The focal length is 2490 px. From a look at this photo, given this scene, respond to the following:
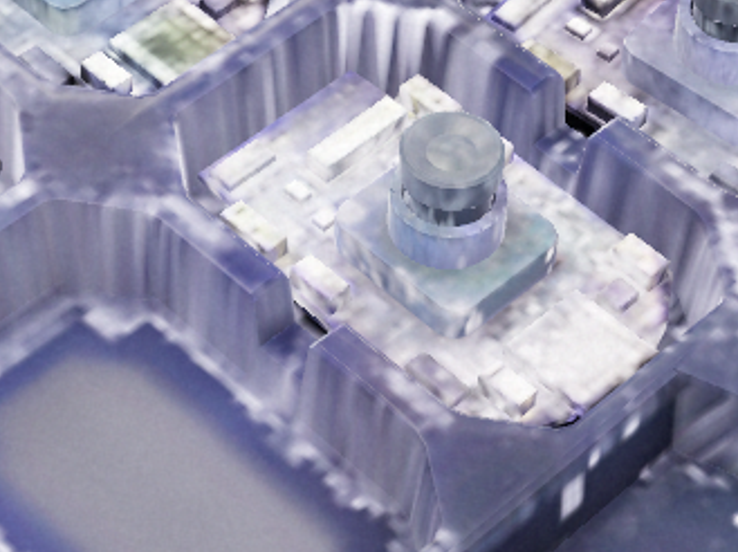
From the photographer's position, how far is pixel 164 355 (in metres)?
0.340

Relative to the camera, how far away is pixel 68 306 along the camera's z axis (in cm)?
34.5

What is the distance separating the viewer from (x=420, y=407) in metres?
0.315

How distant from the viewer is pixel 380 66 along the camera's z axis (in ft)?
1.204

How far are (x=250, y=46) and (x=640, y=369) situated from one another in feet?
0.254

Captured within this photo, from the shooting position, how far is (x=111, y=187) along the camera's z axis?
0.338 meters

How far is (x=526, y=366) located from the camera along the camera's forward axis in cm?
32.9

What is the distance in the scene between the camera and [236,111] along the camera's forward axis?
0.357 metres

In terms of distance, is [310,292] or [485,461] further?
[310,292]

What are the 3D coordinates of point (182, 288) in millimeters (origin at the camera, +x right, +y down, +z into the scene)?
(-25, 2, 339)

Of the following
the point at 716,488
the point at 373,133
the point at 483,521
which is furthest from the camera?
the point at 373,133

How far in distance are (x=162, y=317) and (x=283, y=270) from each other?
1.9 cm

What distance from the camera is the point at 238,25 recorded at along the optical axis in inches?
14.65

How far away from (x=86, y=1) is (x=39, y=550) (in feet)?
0.292

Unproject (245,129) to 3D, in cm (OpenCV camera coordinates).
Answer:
(-1.8, -2.1, 36.0)

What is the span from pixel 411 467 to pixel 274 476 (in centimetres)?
2.1

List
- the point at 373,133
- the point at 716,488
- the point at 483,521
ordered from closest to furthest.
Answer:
the point at 483,521, the point at 716,488, the point at 373,133

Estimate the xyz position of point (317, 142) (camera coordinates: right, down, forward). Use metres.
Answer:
(-0.007, -0.019, 0.355)

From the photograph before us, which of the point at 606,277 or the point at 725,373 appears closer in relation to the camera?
the point at 725,373

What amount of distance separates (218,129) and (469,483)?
7.6 centimetres

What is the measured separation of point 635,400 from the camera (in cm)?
31.6

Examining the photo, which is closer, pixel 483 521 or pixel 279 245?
pixel 483 521
